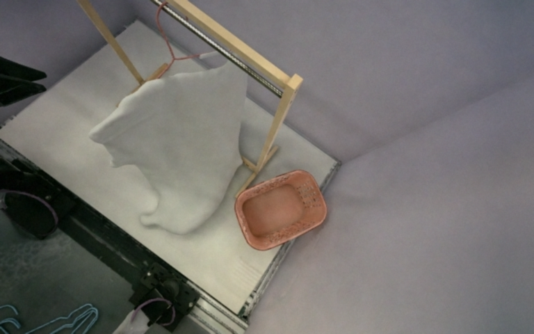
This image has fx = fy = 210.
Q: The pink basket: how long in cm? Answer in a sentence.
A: The estimate for the length of the pink basket is 29.6 cm.
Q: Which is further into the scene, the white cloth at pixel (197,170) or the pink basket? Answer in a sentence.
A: Of the white cloth at pixel (197,170) and the pink basket, the more distant from the viewpoint is the pink basket.
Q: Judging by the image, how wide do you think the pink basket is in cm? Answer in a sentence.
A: The width across the pink basket works out to 20.2 cm.
